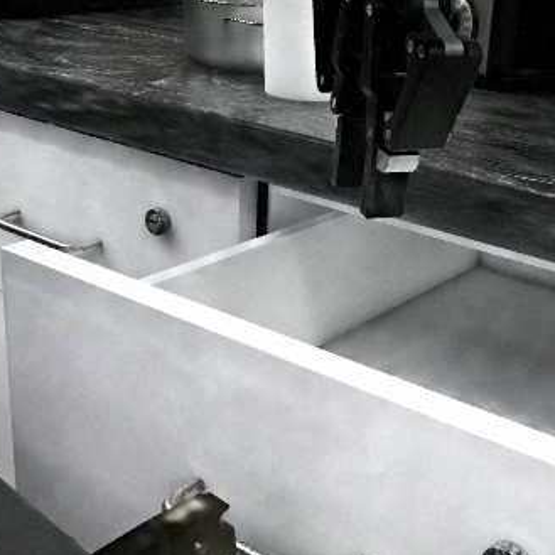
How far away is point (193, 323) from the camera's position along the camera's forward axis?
481mm

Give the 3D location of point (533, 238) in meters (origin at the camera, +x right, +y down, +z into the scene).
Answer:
(0.144, -0.022, 0.560)

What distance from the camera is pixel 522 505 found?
38.5cm

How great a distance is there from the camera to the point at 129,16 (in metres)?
1.108

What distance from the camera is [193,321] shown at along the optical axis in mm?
482

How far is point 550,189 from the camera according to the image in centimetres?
55.4

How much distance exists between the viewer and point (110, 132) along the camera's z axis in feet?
2.513

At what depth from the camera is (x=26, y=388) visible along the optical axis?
0.585m

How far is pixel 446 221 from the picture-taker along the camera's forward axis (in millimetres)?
595

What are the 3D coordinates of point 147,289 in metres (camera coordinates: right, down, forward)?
(-0.064, 0.006, 0.516)

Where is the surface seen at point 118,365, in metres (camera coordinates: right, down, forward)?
(-0.079, 0.044, 0.525)

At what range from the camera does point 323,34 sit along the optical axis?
52.6 centimetres
